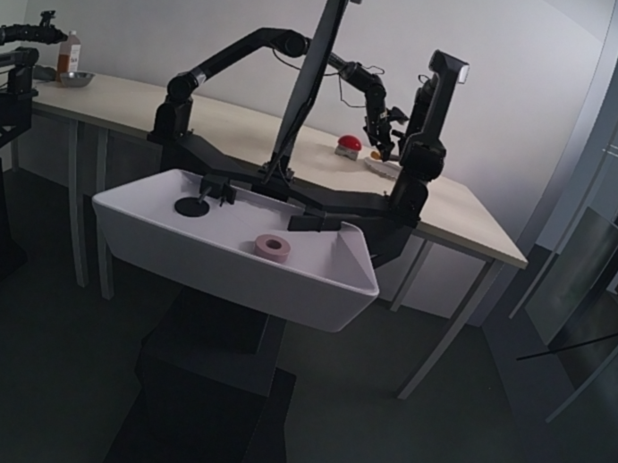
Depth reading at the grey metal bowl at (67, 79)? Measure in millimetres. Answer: 1017
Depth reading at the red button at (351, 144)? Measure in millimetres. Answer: 1139
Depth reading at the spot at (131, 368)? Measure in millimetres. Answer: 994
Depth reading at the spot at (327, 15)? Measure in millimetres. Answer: 574
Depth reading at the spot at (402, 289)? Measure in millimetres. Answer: 1670
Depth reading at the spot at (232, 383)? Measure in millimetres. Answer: 570
